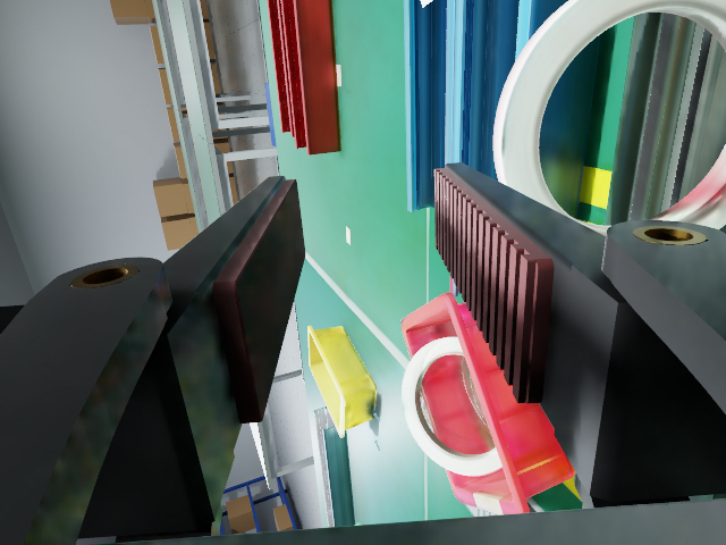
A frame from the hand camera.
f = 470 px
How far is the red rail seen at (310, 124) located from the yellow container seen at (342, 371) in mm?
339 mm.
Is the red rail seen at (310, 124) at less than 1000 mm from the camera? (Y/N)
Y.
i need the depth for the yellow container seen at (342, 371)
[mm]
668 mm.
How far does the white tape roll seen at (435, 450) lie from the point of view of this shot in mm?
370 mm.
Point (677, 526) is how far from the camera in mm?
22 mm.
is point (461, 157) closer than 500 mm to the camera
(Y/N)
Y.
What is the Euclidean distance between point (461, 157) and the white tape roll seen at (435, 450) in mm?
227 mm.
